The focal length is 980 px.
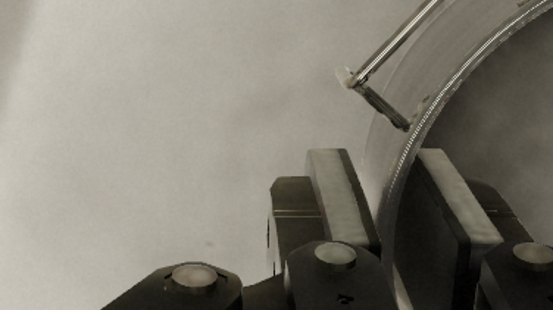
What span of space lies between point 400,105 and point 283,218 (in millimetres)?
33

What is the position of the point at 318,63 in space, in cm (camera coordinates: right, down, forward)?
(0.9, -1.9, 20.7)

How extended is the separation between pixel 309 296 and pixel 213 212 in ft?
0.339

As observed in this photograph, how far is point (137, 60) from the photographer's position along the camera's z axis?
0.204 metres

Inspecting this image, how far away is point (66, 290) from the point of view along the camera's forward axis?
0.225 metres

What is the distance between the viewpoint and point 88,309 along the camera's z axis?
0.746ft

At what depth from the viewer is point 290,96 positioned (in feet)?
0.689

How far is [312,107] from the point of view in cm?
21.1

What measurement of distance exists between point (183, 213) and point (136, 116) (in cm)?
2.5

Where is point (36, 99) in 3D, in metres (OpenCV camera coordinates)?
(-0.052, -0.012, 0.206)

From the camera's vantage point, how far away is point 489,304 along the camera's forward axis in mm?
128

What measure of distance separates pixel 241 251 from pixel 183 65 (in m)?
0.046

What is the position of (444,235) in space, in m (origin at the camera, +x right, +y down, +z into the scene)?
(0.024, 0.011, 0.142)

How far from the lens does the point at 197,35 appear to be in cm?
20.3

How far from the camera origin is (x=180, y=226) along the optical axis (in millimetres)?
220

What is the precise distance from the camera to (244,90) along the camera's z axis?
8.22 inches
